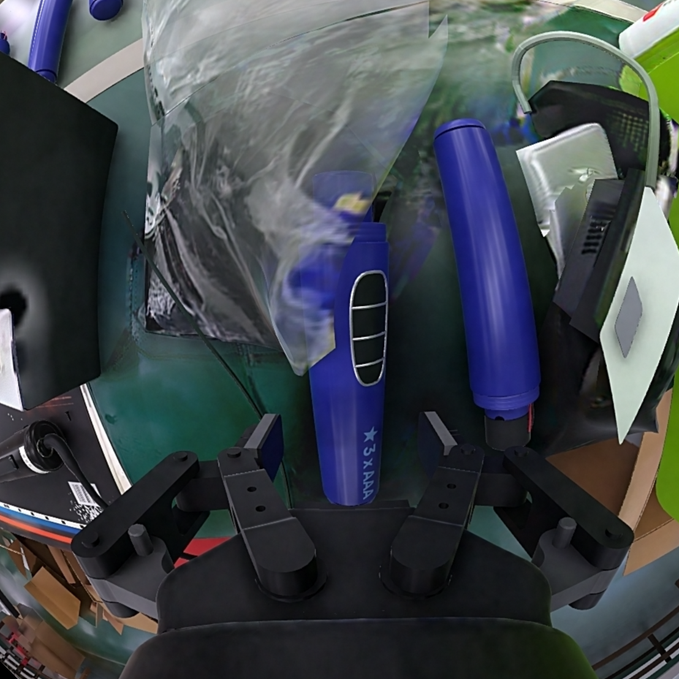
**Where along the depth axis is point <87, 61>, counting from the camera?**
I'd estimate 15.9cm.

**In this picture, how far from the camera is the blue tube at <498, 279>?**
Somewhere near 14.1cm.

**Is point <626, 110> or point <672, 185> the nearer one?**
It's point <672, 185>.

